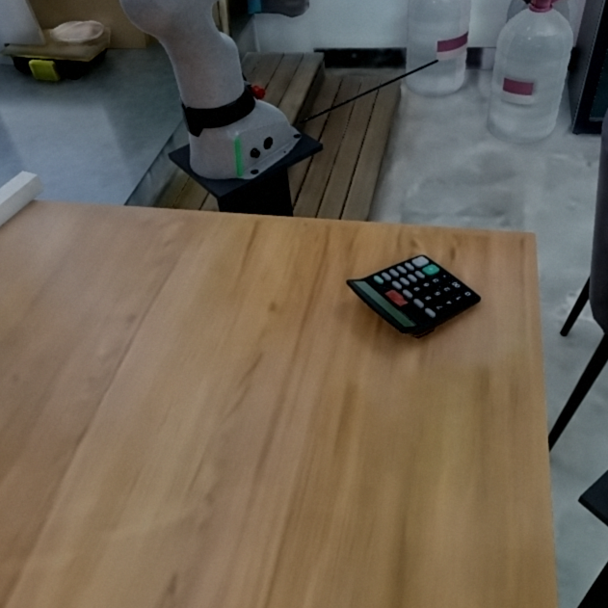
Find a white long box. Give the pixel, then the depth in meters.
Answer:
[4, 205], 1.068 meters

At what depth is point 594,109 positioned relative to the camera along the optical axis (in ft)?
7.595

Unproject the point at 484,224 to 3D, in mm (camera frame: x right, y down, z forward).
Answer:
(613, -270, 2103)

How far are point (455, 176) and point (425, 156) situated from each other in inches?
6.85

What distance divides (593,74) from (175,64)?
1.825 metres

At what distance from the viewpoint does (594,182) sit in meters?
2.203

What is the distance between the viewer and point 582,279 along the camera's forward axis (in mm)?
1890

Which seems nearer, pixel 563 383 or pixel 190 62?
pixel 190 62

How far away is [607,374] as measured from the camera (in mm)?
1653

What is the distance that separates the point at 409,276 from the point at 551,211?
4.808 ft

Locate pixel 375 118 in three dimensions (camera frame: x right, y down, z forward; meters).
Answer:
(0.286, -0.743, 2.447)

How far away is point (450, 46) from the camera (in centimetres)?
253.5

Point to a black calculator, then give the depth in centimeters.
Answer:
[402, 292], 83.8 centimeters

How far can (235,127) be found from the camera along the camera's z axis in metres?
1.042

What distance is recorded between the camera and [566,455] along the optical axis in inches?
59.36

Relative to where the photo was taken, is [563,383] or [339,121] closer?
[563,383]

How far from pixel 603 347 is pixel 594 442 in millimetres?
422

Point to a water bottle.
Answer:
(450, 18)

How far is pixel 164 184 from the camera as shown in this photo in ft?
6.860
